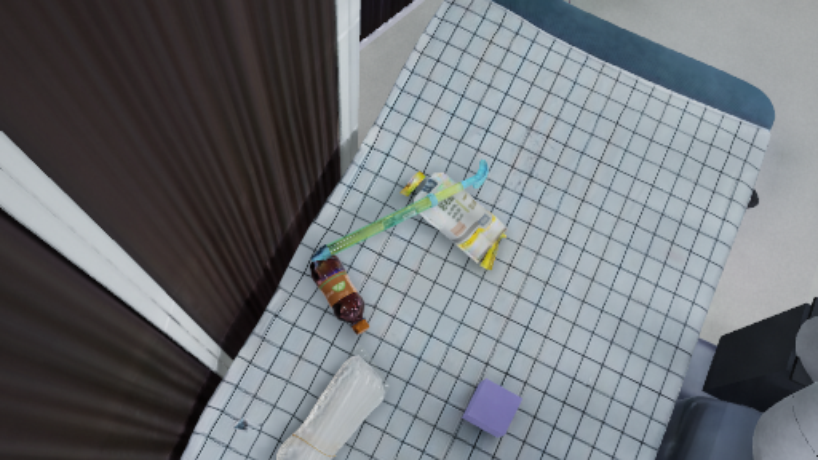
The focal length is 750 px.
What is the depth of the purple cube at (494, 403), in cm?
125.5
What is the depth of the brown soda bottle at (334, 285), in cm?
131.2
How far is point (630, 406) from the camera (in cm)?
132.1
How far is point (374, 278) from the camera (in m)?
1.363
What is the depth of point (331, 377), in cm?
130.2
